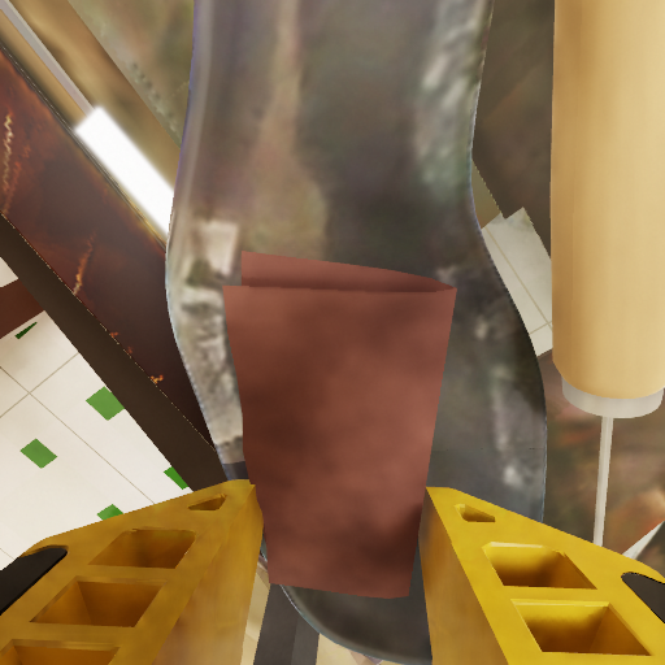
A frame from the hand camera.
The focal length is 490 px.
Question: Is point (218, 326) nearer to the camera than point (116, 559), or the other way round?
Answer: point (116, 559)

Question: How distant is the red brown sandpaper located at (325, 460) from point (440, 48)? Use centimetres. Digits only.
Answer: 6.7

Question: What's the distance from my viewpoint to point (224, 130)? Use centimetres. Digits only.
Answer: 8.4

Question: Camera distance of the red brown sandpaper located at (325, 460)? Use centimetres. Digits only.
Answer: 8.3

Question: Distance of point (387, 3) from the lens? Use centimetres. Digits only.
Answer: 7.2

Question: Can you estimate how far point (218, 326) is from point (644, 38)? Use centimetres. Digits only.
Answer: 8.7

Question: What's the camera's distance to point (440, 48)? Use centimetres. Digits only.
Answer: 7.5

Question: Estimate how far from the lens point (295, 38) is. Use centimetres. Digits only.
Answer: 7.6

